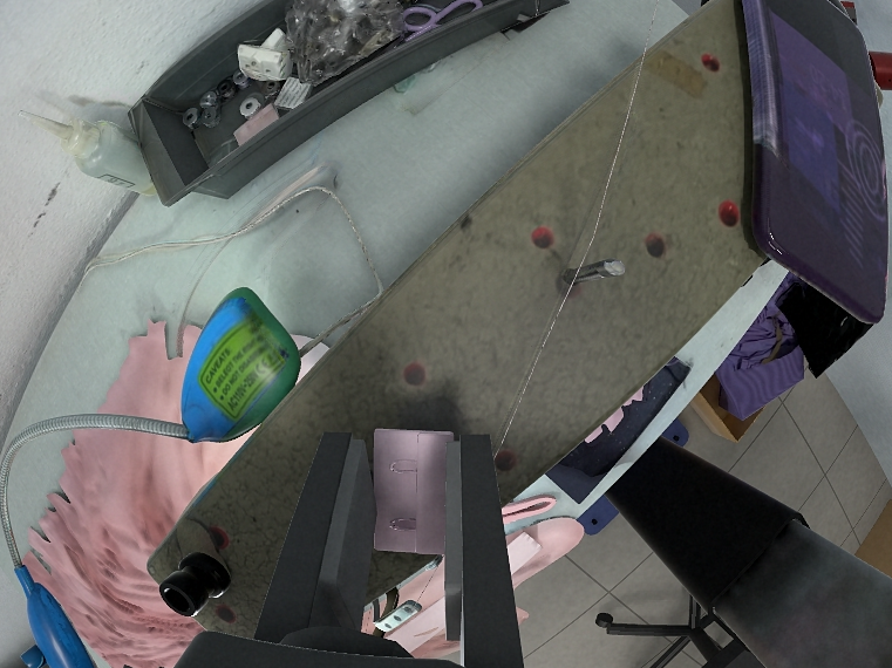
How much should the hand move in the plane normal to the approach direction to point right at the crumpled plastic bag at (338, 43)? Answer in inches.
3.8 inches left; 5.6 inches up.
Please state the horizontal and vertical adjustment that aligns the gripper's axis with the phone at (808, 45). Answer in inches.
6.4 inches right; 5.1 inches up.
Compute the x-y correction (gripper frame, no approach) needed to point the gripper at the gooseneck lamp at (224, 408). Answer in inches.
3.1 inches left; 0.9 inches down.
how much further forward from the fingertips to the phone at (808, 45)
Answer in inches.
3.7 inches.
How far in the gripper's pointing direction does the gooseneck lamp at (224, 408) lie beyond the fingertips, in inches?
1.9 inches.
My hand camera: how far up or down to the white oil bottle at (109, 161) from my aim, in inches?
2.7 inches up.
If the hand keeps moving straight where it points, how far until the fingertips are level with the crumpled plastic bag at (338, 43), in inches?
14.4 inches.
